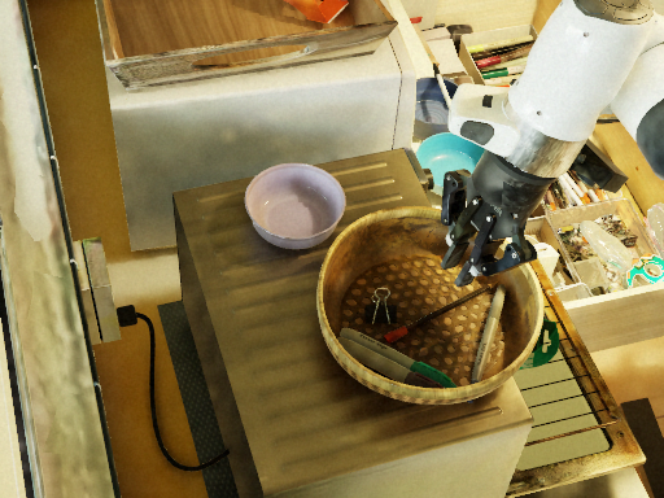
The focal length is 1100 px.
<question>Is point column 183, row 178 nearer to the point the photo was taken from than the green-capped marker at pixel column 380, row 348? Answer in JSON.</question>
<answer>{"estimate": false}</answer>
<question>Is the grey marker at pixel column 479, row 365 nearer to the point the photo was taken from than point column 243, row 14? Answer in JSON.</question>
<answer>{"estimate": true}</answer>
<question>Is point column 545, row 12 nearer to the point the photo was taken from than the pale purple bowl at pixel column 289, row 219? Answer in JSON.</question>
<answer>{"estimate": false}</answer>
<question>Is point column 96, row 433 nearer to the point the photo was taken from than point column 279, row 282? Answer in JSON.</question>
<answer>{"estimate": true}</answer>
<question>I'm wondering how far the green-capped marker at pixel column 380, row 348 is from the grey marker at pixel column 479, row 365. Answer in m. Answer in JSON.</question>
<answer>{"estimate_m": 0.11}</answer>
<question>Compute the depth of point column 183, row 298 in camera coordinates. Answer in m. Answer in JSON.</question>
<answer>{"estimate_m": 1.50}</answer>
